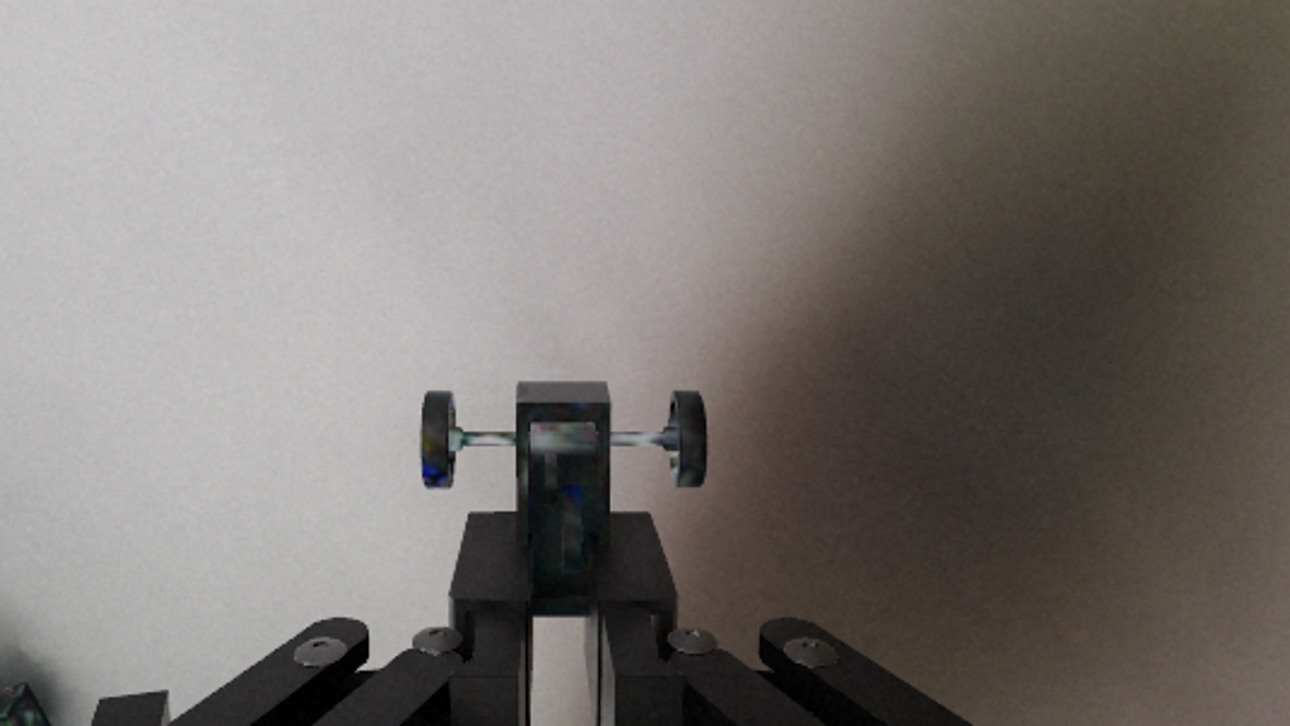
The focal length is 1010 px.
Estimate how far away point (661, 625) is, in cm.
9.5
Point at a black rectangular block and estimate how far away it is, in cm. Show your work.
Pixel: (567, 493)
Opposite edges: (563, 381), (563, 616)
Apparent size = 616 - 381 = 235 px
Real size ≈ 2.5 cm
Distance from the camera = focal length × real size / apparent size = 1010 × 2.5 / 235 = 10.7 cm
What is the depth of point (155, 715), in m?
0.084
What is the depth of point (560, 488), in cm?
11.0
